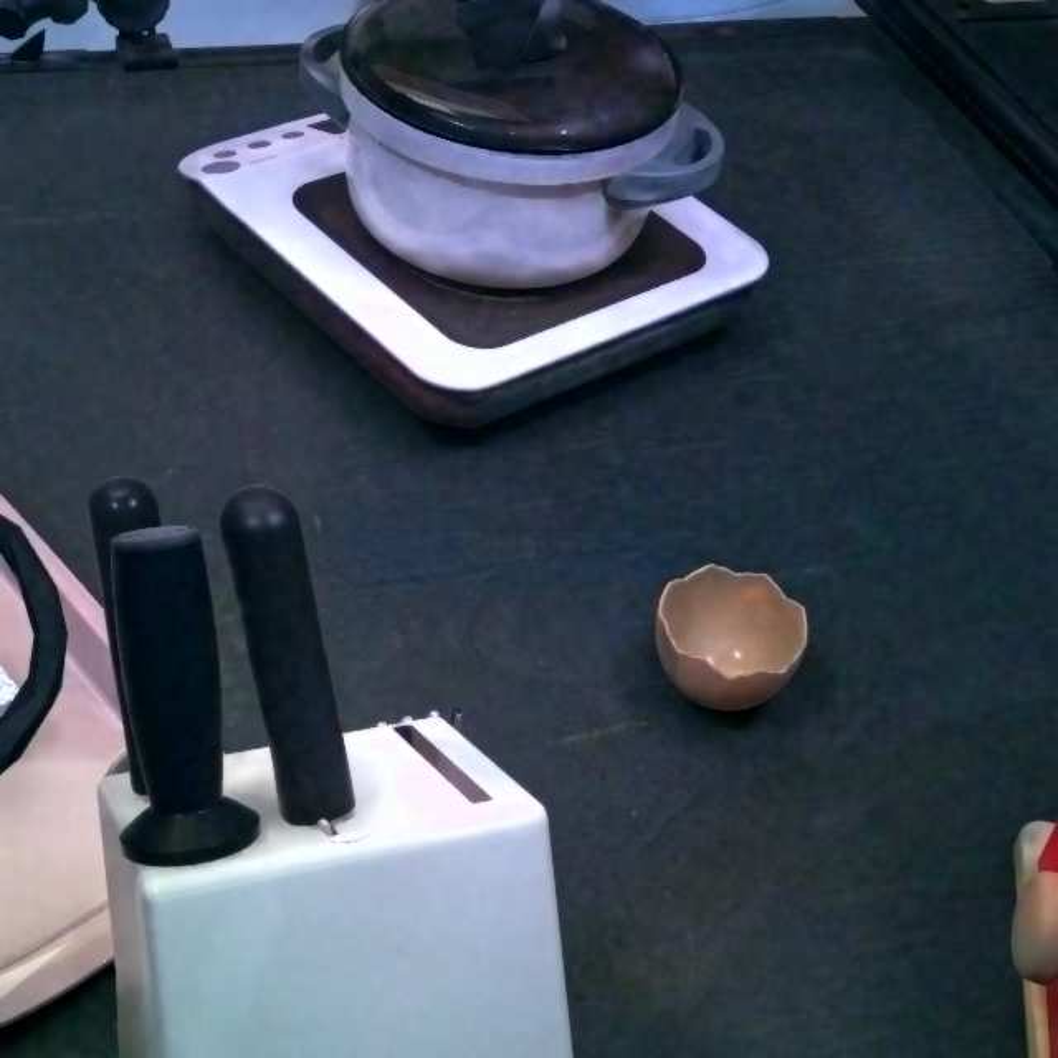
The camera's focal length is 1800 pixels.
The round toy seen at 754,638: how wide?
1.6 in wide.
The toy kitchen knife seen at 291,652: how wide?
0.5 in wide.
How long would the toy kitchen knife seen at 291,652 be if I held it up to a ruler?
2.3 in end to end.
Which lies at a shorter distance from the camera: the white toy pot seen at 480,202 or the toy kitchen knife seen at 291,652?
The toy kitchen knife is closer to the camera.
